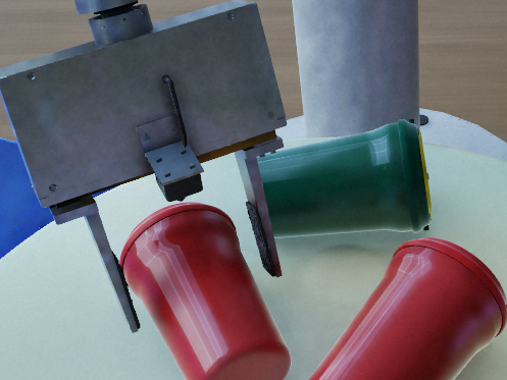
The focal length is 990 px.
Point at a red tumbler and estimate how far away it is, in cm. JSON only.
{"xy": [182, 275], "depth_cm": 65.7}
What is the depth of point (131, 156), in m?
0.615
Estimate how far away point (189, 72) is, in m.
0.616
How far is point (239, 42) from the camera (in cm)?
62.3
